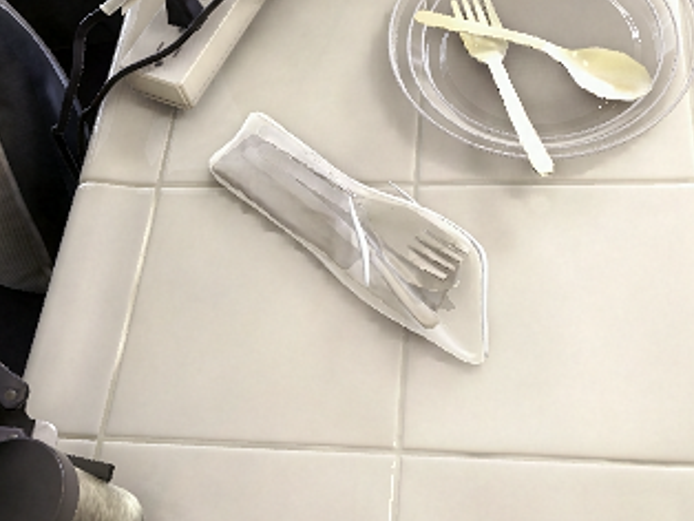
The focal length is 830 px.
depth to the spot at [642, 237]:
0.435 m.
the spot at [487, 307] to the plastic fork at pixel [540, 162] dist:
0.083 m.
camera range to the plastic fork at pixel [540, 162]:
0.440 m.
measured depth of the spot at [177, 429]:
0.431 m.
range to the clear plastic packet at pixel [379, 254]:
0.440 m.
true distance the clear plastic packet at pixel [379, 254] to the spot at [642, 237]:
0.139 m.
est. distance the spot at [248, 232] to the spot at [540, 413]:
0.190 m.
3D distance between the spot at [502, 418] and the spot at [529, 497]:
0.039 m.
